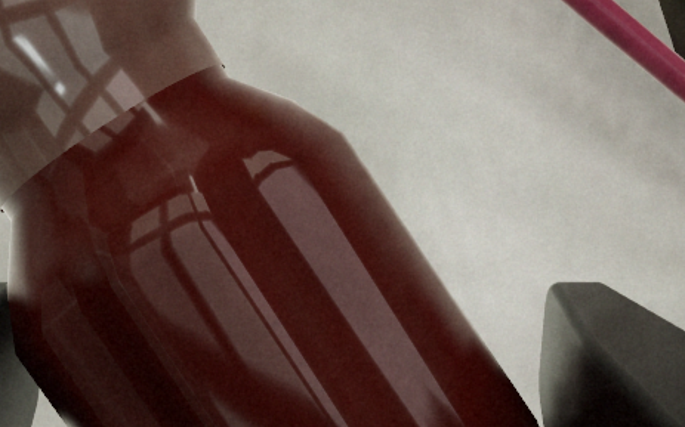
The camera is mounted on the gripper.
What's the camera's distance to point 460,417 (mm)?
I'd estimate 70 millimeters.
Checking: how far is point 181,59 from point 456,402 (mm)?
Estimated: 30 millimeters.
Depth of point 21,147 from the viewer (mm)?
70 millimeters, roughly.
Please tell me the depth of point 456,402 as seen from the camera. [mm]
Roughly 70 millimeters from the viewpoint.
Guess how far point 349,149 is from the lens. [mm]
75 millimeters from the camera.
